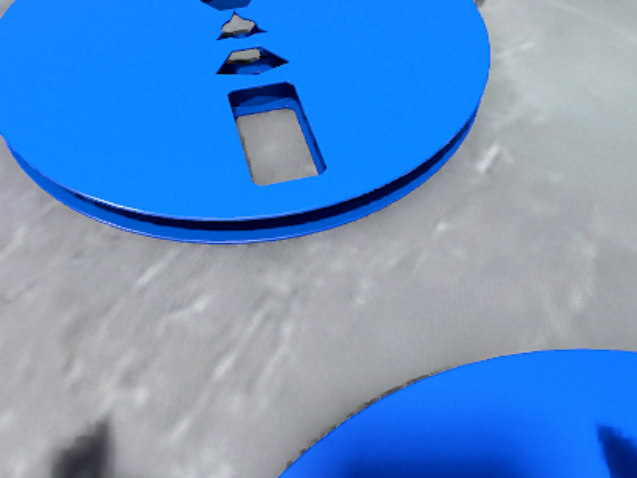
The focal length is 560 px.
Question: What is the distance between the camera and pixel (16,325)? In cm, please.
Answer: 14.5 cm.

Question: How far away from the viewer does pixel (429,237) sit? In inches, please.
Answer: 6.5 in.

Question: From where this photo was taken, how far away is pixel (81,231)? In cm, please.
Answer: 16.4 cm.

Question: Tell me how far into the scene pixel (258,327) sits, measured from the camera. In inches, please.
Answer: 5.8 in.

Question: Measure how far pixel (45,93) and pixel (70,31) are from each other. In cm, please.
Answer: 3.4 cm.

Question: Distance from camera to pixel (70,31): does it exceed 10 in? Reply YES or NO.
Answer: NO.

